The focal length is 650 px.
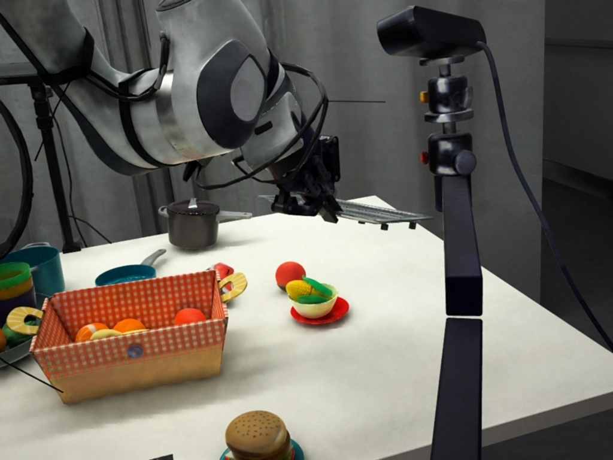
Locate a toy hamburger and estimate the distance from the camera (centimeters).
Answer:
(265, 428), 71.4 centimeters

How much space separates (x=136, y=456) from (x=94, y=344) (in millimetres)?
162

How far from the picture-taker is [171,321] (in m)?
1.047

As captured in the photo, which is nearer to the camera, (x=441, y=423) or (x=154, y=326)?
(x=441, y=423)

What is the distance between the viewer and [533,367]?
895 millimetres

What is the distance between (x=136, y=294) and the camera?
1.035 meters

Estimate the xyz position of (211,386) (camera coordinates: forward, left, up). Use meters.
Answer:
(0.918, 0.134, -0.220)

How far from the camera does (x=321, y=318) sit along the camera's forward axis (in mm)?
1070

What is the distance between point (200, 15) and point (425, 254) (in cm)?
79.1

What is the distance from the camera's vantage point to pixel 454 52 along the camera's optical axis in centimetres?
59.3

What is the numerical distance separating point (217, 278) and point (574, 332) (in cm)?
54.4

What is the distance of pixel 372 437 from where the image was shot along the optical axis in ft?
2.579

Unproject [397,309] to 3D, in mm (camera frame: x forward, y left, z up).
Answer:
(1084, -151, -132)

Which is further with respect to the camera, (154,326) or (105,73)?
(154,326)

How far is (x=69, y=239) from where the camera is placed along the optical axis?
4.870ft

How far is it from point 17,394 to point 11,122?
1.722ft

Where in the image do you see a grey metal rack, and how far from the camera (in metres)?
(364, 218), 0.830 metres

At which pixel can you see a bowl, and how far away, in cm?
(307, 309), 104.4 cm

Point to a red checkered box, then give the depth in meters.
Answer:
[193,359], 0.914 meters

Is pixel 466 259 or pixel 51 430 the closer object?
pixel 466 259

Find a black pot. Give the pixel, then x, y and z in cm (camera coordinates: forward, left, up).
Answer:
[196,237], at (139.3, 23.4, -1.6)

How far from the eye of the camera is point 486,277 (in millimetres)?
1169
